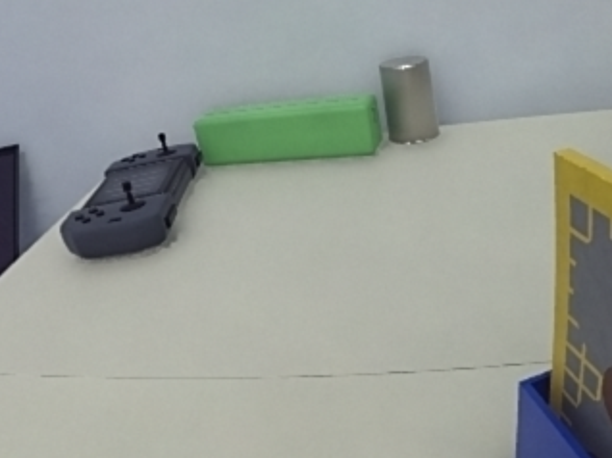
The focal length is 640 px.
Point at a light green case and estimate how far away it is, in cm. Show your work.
Pixel: (287, 131)
Opposite edges: (196, 141), (380, 122)
Apparent size = sqrt((380 - 196)^2 + (141 - 122)^2) = 185 px
True size ≈ 19.5 cm
Distance = focal length * true size / apparent size = 640 * 19.5 / 185 = 67.5 cm
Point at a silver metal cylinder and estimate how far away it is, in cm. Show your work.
Pixel: (414, 120)
Opposite edges: (402, 58), (415, 144)
Apparent size = sqrt((415 - 402)^2 + (144 - 58)^2) = 87 px
True size ≈ 8.6 cm
Distance = focal length * true size / apparent size = 640 * 8.6 / 87 = 63.3 cm
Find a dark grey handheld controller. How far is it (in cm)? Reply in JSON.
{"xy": [122, 220], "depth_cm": 50.4}
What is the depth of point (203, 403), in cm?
32.0
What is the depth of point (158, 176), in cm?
59.7
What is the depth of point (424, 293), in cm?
36.7
